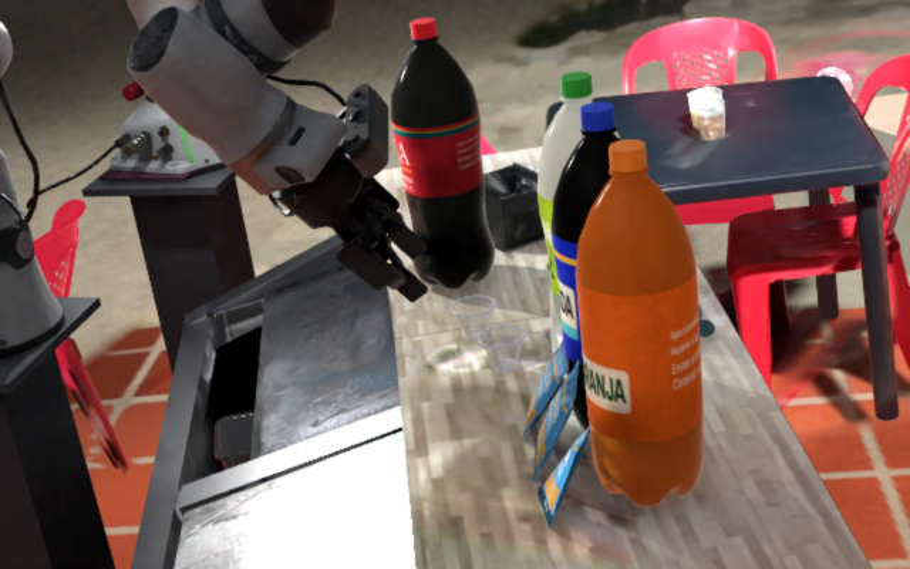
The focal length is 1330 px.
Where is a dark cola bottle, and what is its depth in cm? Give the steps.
Location: (430, 175)
Edge pixels: (425, 38), (457, 289)
Apparent size = sqrt((457 - 425)**2 + (289 - 38)**2) = 253 px
Physical size ~ 30.9 cm
Distance from the camera = focal length * physical size / apparent size = 1330 * 30.9 / 253 = 162.4 cm
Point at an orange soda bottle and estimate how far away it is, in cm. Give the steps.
Location: (653, 396)
Edge pixels: (581, 340), (699, 333)
Apparent size = sqrt((699 - 581)**2 + (340 - 333)**2) = 118 px
Physical size ~ 10.0 cm
Distance from the camera = focal length * physical size / apparent size = 1330 * 10.0 / 118 = 112.7 cm
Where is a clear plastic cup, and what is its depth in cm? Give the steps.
Location: (512, 337)
Edge pixels: (489, 356), (525, 334)
Apparent size = sqrt((525 - 489)**2 + (356 - 334)**2) = 42 px
Physical size ~ 4.6 cm
Distance from the camera = focal length * physical size / apparent size = 1330 * 4.6 / 42 = 145.7 cm
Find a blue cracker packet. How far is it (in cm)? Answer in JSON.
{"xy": [546, 389], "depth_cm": 129.7}
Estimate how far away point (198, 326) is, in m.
2.086
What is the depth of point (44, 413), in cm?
172.2
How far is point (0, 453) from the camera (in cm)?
167.1
